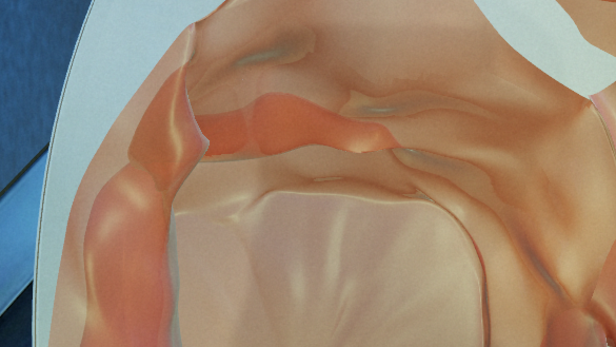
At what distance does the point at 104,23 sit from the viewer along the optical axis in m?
0.290

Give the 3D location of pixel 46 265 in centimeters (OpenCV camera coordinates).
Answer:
(-11.9, 4.1, 25.2)

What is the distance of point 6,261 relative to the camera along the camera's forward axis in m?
1.348

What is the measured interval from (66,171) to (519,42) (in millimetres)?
237

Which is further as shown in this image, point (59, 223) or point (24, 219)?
point (24, 219)

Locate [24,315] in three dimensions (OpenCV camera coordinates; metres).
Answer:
(-0.670, 0.336, 1.319)

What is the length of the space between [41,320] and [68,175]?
2.62 inches

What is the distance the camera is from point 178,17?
0.951ft

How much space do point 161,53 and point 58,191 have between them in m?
0.085

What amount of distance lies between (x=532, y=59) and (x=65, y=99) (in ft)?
0.783

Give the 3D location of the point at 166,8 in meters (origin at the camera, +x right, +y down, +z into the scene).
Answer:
(-0.075, -0.088, 0.292)

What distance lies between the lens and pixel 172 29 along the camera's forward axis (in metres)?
0.288

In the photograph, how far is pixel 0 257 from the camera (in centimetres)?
135.1

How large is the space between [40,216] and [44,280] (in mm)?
30

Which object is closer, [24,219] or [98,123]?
[98,123]

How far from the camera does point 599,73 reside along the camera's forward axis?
27.5 cm

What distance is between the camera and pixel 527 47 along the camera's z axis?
11.03 inches

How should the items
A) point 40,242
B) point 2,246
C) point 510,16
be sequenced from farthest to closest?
point 2,246 > point 510,16 > point 40,242

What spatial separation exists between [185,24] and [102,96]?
57mm

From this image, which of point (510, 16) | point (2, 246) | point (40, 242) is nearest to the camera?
point (40, 242)

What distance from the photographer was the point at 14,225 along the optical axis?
1.373 metres

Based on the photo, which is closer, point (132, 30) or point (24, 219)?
point (132, 30)

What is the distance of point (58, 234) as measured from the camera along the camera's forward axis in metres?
0.256
